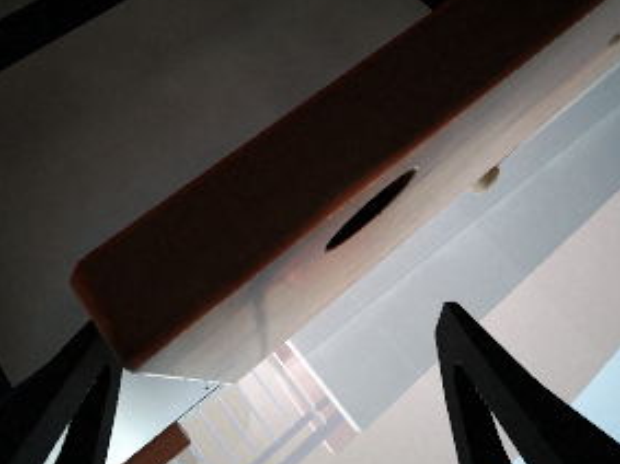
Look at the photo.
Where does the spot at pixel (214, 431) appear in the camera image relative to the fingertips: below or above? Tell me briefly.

The spot at pixel (214, 431) appears below the fingertips in the camera image.

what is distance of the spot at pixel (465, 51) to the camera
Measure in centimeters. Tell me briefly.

I'd estimate 10.7 centimeters.

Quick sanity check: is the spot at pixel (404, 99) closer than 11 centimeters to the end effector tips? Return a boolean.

true

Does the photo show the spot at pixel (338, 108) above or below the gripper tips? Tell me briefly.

In the photo, the spot at pixel (338, 108) is above the gripper tips.

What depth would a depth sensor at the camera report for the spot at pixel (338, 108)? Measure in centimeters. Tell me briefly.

About 10.1 centimeters.

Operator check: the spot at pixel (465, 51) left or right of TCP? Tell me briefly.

For the spot at pixel (465, 51), it's right.

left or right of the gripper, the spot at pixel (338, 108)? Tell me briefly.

From what I can see, right.

